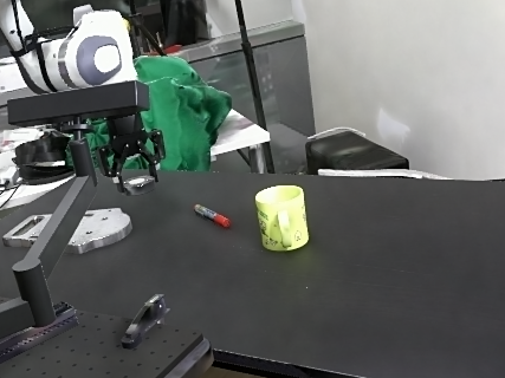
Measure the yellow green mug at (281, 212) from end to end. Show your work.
True size ≈ 12.6 cm
Opposite edges: (277, 186), (288, 250)
Apparent size = sqrt((288 - 277)^2 + (250 - 186)^2) = 65 px
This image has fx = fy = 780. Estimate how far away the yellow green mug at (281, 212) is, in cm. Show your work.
Depth = focal length * true size / apparent size = 780 * 12.6 / 65 = 151.2 cm
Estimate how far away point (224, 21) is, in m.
3.366
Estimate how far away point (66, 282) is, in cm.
147.8
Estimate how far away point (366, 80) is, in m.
2.888
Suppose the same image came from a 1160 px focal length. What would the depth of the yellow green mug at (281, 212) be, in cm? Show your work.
Depth = focal length * true size / apparent size = 1160 * 12.6 / 65 = 224.9 cm
